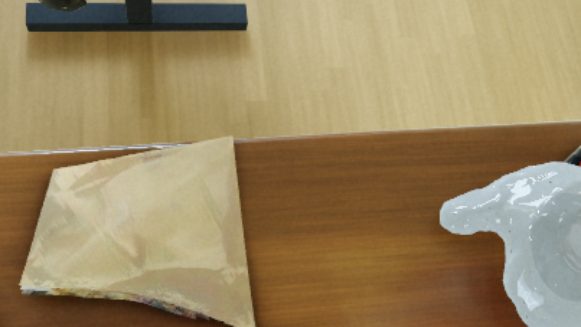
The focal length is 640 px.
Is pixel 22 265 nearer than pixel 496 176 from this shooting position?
Yes

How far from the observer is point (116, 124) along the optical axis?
1694mm

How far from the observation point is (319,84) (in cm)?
184.3

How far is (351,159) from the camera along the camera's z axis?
0.611m

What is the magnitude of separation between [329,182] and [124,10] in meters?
1.341

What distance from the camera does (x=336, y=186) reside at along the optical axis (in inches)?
23.57

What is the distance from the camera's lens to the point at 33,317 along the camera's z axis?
1.674 feet

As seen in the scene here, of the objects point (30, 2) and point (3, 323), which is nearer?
point (3, 323)

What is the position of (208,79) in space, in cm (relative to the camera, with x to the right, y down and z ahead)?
(-23.0, -23.4, 178.7)

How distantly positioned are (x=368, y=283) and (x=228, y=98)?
126.3 cm

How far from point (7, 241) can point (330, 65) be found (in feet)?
4.706

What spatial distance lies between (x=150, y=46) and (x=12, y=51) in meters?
0.366

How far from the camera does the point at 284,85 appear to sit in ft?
5.979

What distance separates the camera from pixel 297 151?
60.3cm

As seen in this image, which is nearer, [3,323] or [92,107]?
[3,323]

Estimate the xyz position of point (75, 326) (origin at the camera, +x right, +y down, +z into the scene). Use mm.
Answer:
(-172, 131, 514)

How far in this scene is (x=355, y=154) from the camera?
61.3cm

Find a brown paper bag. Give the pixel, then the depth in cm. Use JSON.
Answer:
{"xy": [113, 231], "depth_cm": 53.2}
